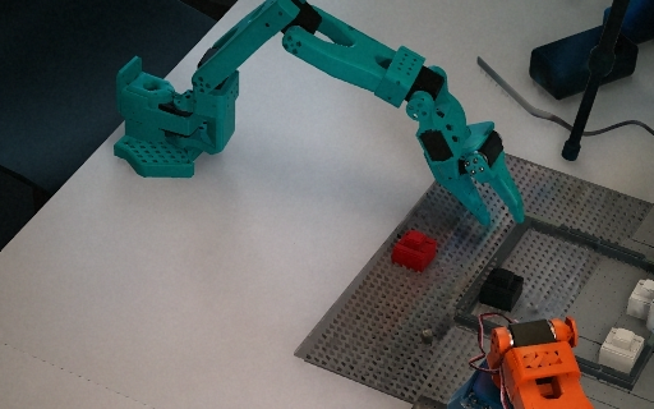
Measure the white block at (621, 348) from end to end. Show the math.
Real span ~ 3.8 cm
Endpoints: (614, 368), (628, 330)
Span in the image = sqrt((628 - 614)**2 + (368 - 330)**2) = 40 px
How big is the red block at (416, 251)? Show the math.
Real span ~ 4.0 cm
Endpoints: (396, 244), (432, 258)
Span in the image = sqrt((432 - 396)**2 + (258 - 244)**2) = 39 px
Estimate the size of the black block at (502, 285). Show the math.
Real span ~ 3.8 cm
Endpoints: (495, 307), (508, 269)
Span in the image = sqrt((508 - 495)**2 + (307 - 269)**2) = 40 px
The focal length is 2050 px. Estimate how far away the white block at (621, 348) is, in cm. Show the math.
Depth = focal length * real span / span in the image = 2050 * 3.8 / 40 = 194.8 cm
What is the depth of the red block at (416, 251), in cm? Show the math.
Depth = focal length * real span / span in the image = 2050 * 4.0 / 39 = 210.3 cm
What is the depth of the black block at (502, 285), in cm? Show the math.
Depth = focal length * real span / span in the image = 2050 * 3.8 / 40 = 194.8 cm
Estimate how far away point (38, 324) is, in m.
1.92
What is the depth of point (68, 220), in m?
2.04
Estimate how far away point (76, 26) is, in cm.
283.5
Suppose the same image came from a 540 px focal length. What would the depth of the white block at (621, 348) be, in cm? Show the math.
Depth = focal length * real span / span in the image = 540 * 3.8 / 40 = 51.3 cm
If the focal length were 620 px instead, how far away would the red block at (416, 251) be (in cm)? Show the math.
Depth = focal length * real span / span in the image = 620 * 4.0 / 39 = 63.6 cm
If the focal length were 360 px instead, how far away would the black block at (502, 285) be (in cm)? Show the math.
Depth = focal length * real span / span in the image = 360 * 3.8 / 40 = 34.2 cm
